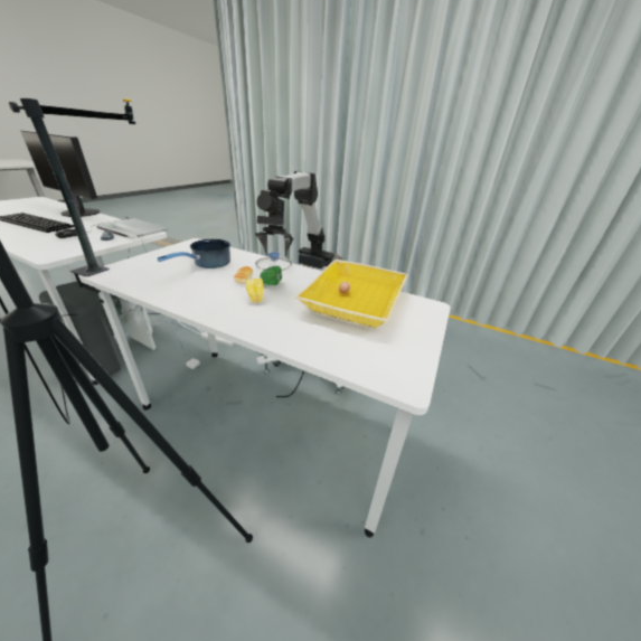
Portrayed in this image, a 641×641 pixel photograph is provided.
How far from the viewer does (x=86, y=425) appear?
73.8 centimetres

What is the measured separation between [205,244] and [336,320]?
803 millimetres

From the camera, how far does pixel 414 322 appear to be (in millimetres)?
1017

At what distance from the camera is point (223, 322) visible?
3.159ft

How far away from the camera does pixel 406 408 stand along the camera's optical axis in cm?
71.9

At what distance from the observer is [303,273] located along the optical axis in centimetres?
131.8

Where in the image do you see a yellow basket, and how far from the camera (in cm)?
[364,286], 120.7 cm

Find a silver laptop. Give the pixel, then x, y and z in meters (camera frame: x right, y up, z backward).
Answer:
[134, 231], at (-1.032, 0.503, -1.628)

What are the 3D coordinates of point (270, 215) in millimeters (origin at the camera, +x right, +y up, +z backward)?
(-182, 389, -1047)

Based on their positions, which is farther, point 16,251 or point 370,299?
point 16,251

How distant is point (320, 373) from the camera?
802 millimetres

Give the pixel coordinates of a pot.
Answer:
(201, 258)

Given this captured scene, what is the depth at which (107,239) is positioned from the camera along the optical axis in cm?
153.0

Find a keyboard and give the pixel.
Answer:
[21,218]

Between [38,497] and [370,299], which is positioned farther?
[370,299]

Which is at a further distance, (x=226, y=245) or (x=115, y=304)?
(x=115, y=304)

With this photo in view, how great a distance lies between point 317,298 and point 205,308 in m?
0.40

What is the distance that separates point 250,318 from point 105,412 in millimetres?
503

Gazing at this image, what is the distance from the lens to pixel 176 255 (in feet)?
3.84

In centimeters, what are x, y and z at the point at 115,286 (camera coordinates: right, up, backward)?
(-77.7, 13.0, -112.7)

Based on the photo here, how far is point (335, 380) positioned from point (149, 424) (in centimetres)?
48.4
